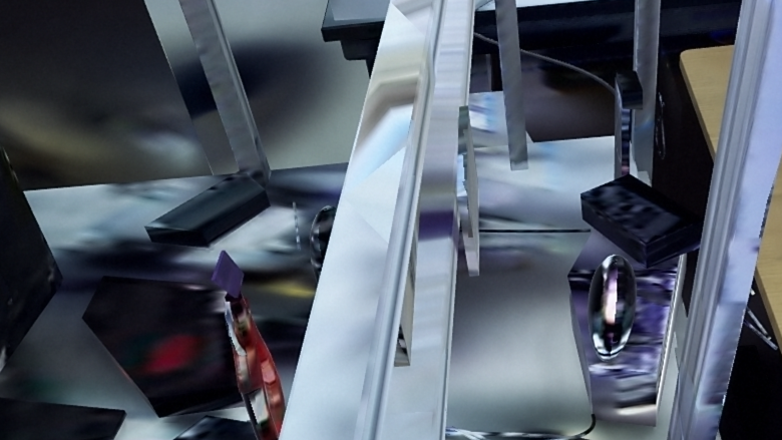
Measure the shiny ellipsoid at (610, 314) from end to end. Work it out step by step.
Real size: about 12.9 cm
Opposite edges: (606, 360), (616, 254)
Size in pixels = sqrt((616 - 606)^2 + (360 - 254)^2) = 106 px
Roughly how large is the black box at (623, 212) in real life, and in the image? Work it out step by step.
Real size: about 15.7 cm
Opposite edges: (588, 190), (688, 252)
Size in pixels = sqrt((688 - 588)^2 + (252 - 190)^2) = 118 px
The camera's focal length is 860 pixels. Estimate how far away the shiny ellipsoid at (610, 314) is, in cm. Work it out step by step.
Distance from the camera = focal length * real size / size in pixels = 860 * 12.9 / 106 = 104.7 cm
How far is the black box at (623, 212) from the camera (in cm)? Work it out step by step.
Distance from the camera = focal length * real size / size in pixels = 860 * 15.7 / 118 = 114.4 cm
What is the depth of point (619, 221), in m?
1.13
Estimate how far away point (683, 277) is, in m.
1.22
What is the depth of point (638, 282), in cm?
110.8
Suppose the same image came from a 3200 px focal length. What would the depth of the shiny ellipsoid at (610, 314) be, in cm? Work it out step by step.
Distance from the camera = focal length * real size / size in pixels = 3200 * 12.9 / 106 = 389.4 cm
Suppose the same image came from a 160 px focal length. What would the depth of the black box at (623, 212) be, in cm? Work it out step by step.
Distance from the camera = focal length * real size / size in pixels = 160 * 15.7 / 118 = 21.3 cm
